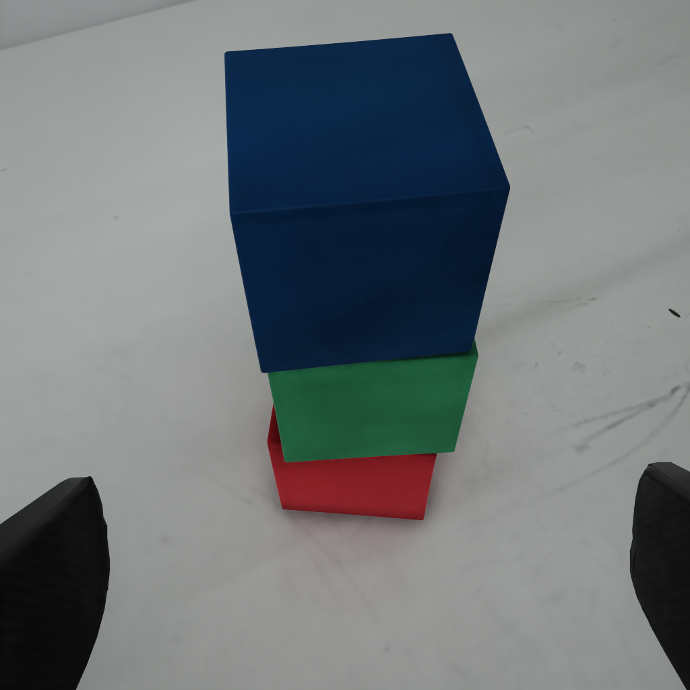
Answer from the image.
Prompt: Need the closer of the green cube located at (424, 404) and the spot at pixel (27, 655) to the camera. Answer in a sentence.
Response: I'd say the spot at pixel (27, 655).

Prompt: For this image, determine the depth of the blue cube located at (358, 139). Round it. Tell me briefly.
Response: Close to 13 cm.

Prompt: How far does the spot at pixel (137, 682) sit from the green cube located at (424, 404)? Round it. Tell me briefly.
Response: Approximately 13 cm.

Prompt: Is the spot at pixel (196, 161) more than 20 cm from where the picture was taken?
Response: yep

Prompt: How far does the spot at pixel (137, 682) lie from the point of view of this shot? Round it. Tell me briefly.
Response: 21 cm or so.

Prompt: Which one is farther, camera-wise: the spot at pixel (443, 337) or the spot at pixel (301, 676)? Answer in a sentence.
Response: The spot at pixel (301, 676) is further.

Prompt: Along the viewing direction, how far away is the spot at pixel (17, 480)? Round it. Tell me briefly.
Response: Somewhere near 25 cm.

